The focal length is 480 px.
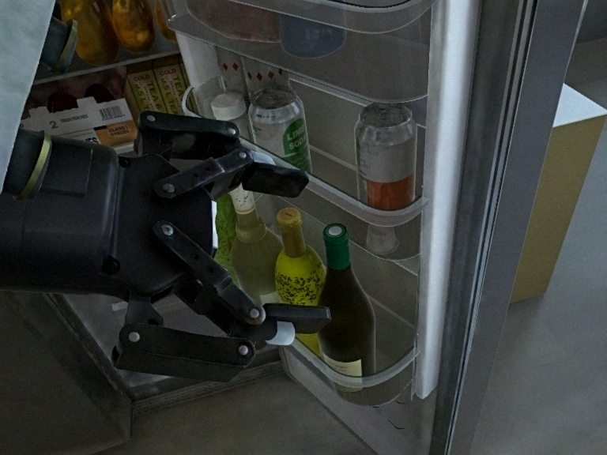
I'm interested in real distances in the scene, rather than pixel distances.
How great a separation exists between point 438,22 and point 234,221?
0.458 metres

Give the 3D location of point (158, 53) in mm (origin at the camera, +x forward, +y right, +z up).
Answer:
(880, -268, 321)

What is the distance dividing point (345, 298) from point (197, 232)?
33.8 centimetres

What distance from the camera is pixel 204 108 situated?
70.7 cm

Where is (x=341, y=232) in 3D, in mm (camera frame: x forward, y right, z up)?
(508, 41, -5)

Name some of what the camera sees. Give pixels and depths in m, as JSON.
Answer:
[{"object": "orange oval produce", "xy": [137, 31], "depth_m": 0.848}]

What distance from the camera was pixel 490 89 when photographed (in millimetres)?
381

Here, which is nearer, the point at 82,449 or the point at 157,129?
the point at 157,129

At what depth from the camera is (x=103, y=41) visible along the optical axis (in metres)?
0.837

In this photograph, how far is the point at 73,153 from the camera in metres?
0.205

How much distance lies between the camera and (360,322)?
575 millimetres

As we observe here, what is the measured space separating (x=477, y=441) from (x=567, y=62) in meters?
1.074

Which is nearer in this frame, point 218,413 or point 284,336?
point 284,336

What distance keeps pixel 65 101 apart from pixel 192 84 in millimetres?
437

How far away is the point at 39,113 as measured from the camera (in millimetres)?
951

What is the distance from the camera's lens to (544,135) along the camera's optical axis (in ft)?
1.556

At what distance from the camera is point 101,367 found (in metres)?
1.195

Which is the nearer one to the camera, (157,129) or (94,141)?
(157,129)
